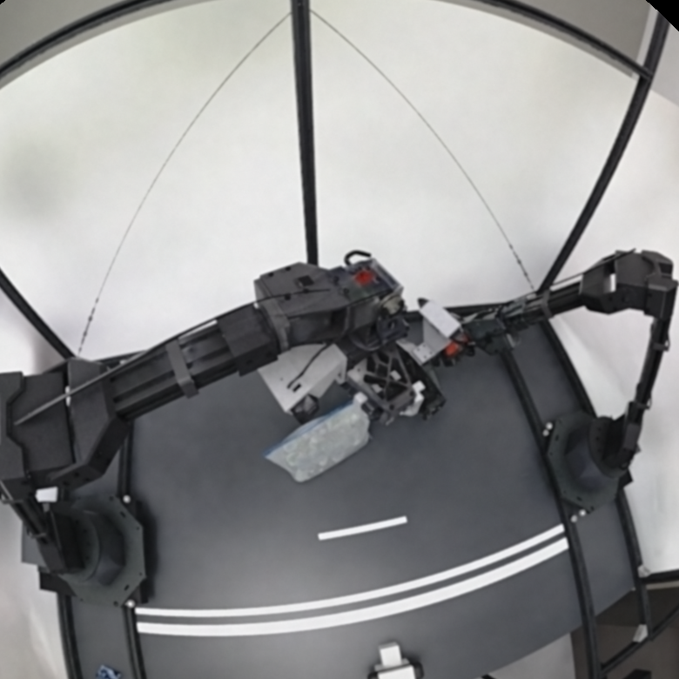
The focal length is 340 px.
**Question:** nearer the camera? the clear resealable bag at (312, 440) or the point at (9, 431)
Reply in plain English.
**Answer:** The point at (9, 431).

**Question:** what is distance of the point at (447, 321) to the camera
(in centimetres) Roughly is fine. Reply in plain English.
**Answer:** It's 44 centimeters away.

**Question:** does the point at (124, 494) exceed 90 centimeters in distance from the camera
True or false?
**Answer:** false

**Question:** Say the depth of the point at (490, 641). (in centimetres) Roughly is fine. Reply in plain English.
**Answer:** 37 centimeters.

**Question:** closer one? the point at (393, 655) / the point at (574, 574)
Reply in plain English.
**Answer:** The point at (393, 655), I think.

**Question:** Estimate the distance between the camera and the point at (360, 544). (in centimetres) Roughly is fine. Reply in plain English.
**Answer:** It's roughly 48 centimeters from the lens.

